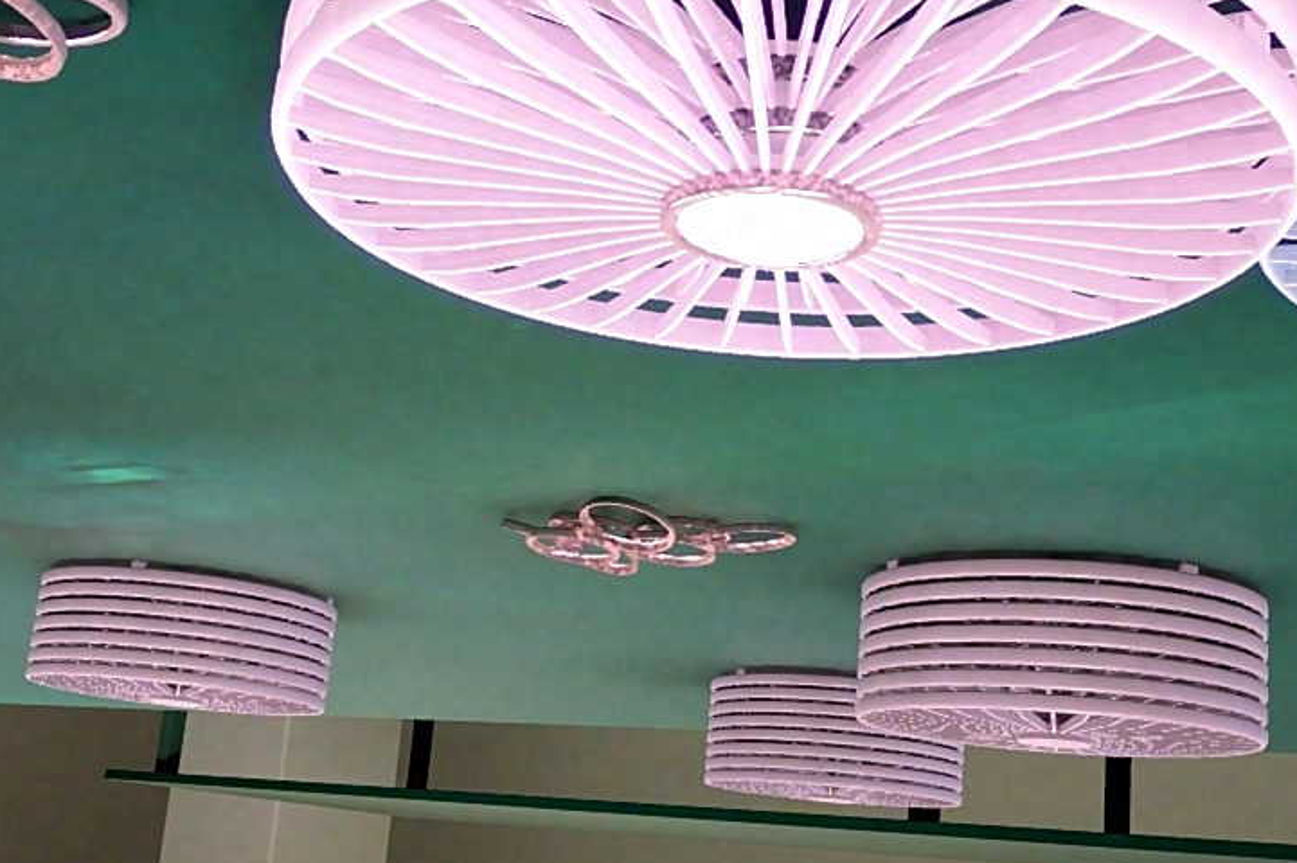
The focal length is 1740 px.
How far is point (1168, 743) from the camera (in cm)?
60.8
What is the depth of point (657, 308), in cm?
37.1
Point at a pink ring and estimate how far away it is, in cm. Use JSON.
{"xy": [15, 72], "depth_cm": 26.0}
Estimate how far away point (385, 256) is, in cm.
28.2
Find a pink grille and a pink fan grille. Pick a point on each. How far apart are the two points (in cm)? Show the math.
Pink grille: pixel (247, 694), depth ≈ 78.7 cm
Pink fan grille: pixel (974, 187), depth ≈ 23.1 cm
Gap in the image plane ≈ 24.6 cm
Depth gap = 78.7 - 23.1 = 55.6 cm
Straight-line distance = sqrt(gap in the image plane^2 + depth gap^2) = sqrt(24.6^2 + 55.6^2) = 60.8 cm
